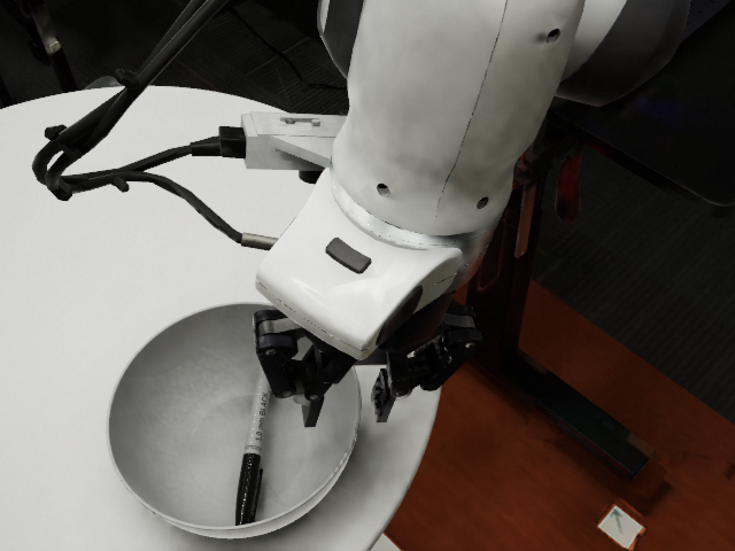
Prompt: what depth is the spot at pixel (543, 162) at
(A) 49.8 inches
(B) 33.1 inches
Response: B

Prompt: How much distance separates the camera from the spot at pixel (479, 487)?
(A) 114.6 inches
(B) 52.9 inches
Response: B

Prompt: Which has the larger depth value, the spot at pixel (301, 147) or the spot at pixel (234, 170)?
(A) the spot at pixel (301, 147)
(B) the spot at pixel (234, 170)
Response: B

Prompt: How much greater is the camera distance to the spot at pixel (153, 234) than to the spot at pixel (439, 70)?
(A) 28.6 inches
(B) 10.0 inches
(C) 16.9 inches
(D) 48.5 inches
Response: C

